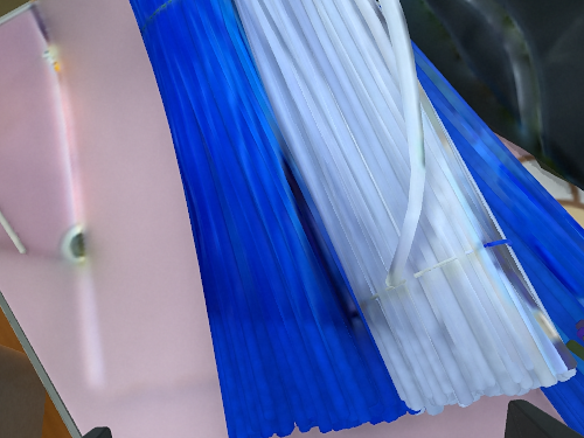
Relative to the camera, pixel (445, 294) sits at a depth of 0.21m.
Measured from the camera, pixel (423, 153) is 0.20m away.
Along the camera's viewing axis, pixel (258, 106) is 0.27m out.
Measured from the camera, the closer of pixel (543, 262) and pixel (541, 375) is pixel (541, 375).
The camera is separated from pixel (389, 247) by 0.22m.
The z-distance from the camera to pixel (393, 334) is 0.22m.
